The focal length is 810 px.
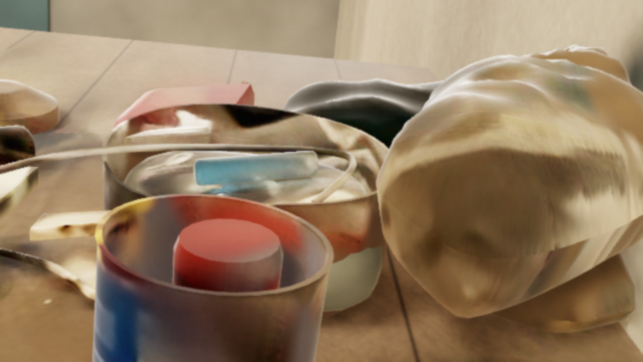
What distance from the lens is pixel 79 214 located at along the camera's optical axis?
0.50 m

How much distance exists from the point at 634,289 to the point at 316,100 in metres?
0.38

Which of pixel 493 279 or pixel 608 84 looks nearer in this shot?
pixel 493 279

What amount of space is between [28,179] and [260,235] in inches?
8.76

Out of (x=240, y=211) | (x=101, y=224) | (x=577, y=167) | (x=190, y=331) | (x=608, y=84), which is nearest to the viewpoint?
(x=190, y=331)

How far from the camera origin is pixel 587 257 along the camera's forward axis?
1.498 ft

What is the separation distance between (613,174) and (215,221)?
0.23m

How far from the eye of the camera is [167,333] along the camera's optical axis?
0.31m

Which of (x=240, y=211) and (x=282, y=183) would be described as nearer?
(x=240, y=211)

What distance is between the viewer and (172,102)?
75.6cm

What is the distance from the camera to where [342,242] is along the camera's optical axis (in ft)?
1.62

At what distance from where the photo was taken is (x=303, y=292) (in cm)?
32.0

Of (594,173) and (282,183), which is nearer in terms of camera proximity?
(594,173)

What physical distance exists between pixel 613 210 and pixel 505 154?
0.298 feet

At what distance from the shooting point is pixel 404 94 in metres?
0.83

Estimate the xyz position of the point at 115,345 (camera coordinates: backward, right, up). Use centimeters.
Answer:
(-33.0, -8.4, -6.7)

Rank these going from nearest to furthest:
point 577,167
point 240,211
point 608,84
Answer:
point 240,211 → point 577,167 → point 608,84

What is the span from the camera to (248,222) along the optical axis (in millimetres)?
382

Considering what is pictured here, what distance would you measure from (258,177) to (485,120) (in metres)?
0.18

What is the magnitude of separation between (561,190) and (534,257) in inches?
1.51

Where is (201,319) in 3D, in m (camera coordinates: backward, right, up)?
(-0.308, -0.046, -0.053)

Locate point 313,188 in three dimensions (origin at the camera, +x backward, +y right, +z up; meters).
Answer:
(-0.563, -0.005, -0.005)

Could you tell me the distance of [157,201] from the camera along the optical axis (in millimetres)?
383
